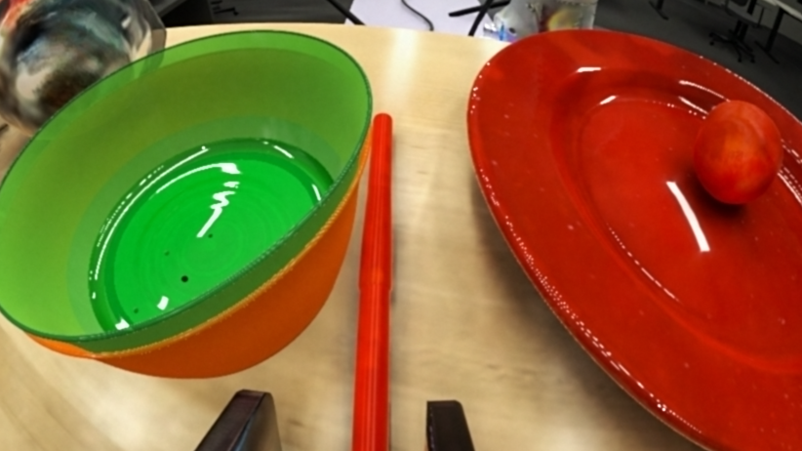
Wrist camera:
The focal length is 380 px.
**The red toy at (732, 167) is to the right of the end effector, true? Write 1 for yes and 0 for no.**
1

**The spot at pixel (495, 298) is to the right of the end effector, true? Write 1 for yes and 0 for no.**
1

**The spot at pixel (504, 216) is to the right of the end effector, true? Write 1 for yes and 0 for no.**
1

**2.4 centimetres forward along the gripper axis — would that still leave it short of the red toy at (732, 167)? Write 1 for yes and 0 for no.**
1

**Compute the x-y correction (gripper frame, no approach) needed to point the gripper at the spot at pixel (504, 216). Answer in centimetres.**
You'd move 3.9 centimetres to the right and 4.2 centimetres up.

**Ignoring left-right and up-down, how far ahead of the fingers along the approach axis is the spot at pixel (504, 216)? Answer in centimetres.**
Still 3.3 centimetres.

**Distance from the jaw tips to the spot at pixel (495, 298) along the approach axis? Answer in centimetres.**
Approx. 4.4 centimetres.

